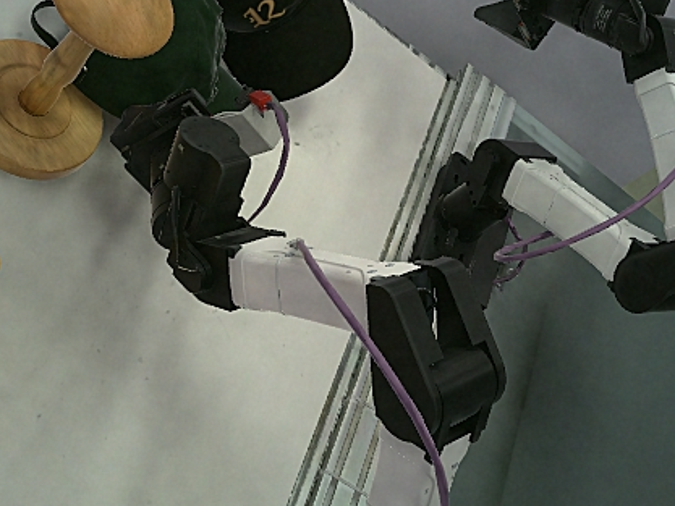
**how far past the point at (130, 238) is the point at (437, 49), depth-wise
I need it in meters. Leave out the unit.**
0.47

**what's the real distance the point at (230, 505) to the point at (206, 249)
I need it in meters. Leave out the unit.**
0.28

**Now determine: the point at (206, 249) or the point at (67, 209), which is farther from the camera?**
point at (67, 209)

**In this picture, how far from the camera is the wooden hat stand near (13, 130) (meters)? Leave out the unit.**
1.26

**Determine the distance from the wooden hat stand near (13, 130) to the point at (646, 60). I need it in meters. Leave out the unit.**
0.65

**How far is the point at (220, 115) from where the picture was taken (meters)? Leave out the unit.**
1.21

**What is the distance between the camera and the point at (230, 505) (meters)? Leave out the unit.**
1.25

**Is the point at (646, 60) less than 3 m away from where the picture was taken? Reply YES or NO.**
YES

